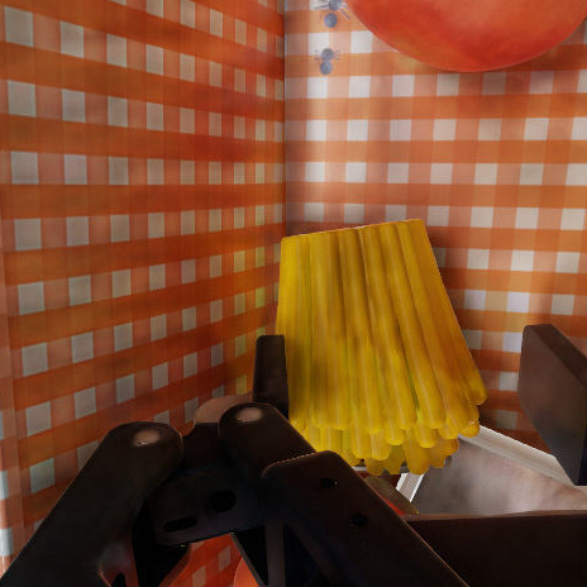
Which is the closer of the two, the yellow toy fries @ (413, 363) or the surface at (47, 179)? surface at (47, 179)
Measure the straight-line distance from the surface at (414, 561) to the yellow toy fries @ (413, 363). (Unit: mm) 78
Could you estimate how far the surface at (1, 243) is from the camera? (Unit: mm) 105
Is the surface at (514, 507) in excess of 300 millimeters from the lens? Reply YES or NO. NO
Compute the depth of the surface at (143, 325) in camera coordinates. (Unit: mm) 135
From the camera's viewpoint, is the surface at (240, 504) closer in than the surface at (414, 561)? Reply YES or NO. NO
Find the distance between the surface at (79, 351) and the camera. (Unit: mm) 120
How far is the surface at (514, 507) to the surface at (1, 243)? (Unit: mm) 131
